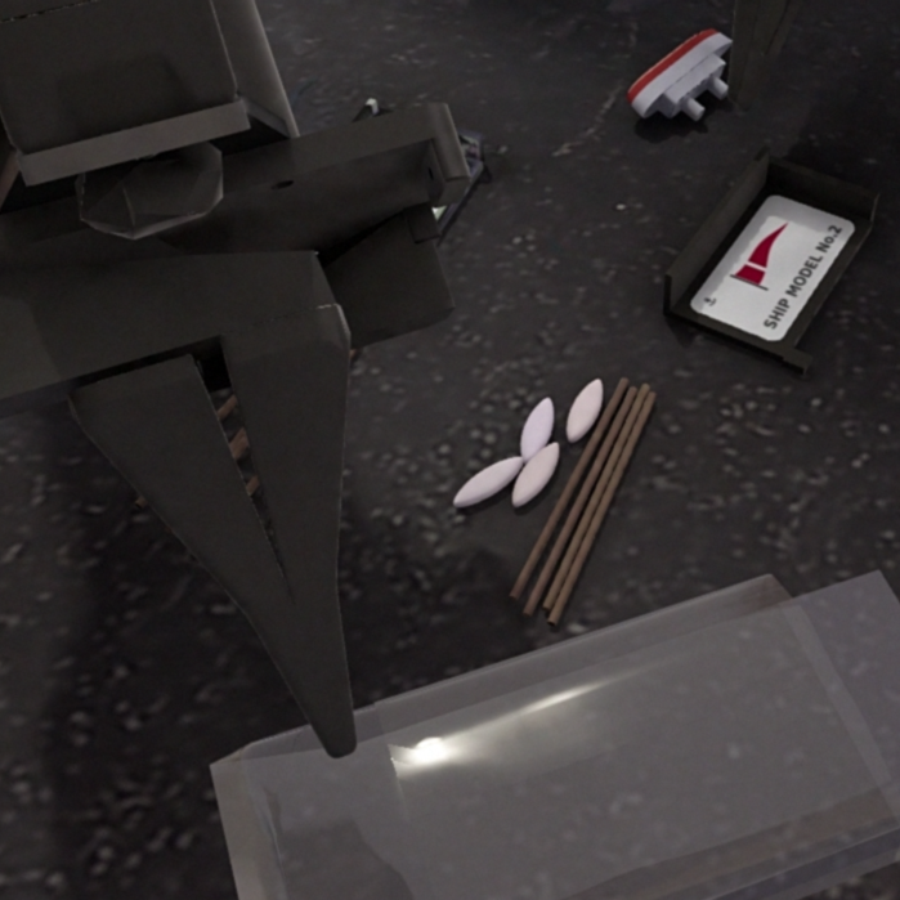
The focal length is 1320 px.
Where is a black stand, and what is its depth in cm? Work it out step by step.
Pixel: (774, 280)
Edge pixels: (703, 224), (835, 283)
Span in the image = sqrt((835 - 703)**2 + (283 - 224)**2) = 145 px
True span ~ 3.9 cm
Depth = focal length * true span / span in the image = 1320 * 3.9 / 145 = 35.5 cm
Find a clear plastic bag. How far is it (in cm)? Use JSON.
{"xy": [381, 882], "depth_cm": 23.4}
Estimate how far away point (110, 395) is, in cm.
20.4
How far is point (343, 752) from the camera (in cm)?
23.6
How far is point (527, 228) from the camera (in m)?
0.369
